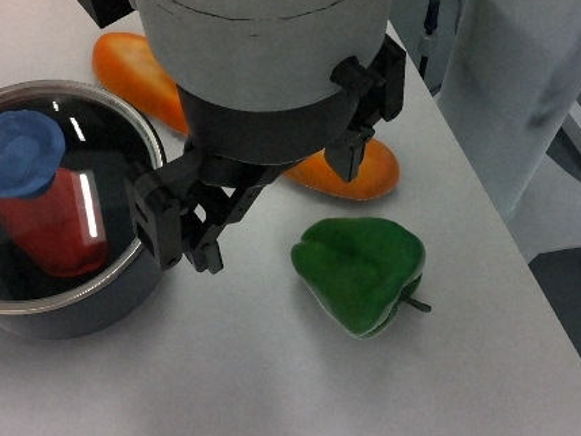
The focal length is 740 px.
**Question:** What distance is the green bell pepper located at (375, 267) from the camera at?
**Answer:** 0.474 m

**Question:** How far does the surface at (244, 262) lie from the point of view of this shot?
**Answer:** 0.553 m

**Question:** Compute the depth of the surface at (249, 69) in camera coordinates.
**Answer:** 0.226 m

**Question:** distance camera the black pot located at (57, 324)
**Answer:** 0.481 m

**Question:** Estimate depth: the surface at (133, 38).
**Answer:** 0.613 m

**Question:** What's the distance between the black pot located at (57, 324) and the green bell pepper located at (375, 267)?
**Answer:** 0.210 m

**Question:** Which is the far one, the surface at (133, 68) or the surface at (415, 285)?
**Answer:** the surface at (133, 68)

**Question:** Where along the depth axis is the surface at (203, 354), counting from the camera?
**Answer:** 0.522 m

